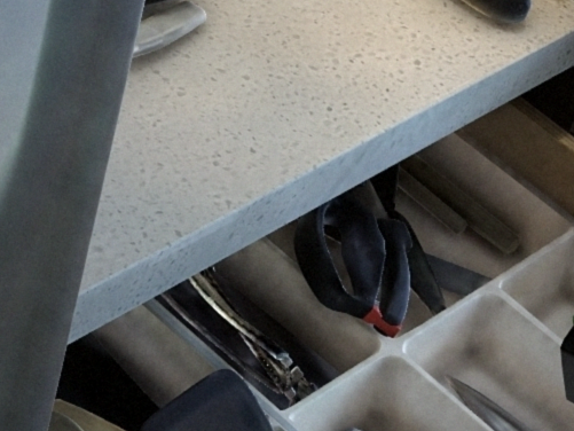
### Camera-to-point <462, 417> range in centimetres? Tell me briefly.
The z-distance from the camera to point <462, 417> is 118.4cm.

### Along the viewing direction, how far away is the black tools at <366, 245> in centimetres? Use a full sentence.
The image puts the black tools at <366, 245> at a depth of 124.7cm.

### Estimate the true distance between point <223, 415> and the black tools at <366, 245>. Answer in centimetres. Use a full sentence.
The segment joining point <223, 415> and the black tools at <366, 245> has a length of 17.5cm.

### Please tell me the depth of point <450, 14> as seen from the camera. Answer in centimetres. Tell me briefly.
Point <450, 14> appears at a camera distance of 127.2cm.

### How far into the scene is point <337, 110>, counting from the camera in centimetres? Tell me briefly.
Along the camera's viewing axis, point <337, 110> is 117.7cm out.

